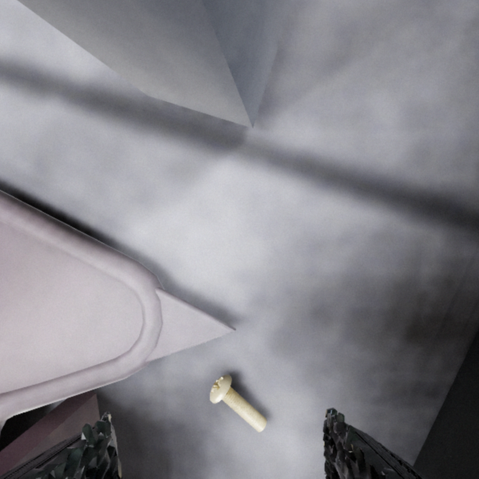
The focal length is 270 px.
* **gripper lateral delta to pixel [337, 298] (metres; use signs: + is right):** 0.04
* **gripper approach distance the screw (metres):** 0.05
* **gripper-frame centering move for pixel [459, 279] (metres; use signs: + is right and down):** (0.09, -0.03)
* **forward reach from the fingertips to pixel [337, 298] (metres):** 0.05
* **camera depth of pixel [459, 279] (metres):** 0.11
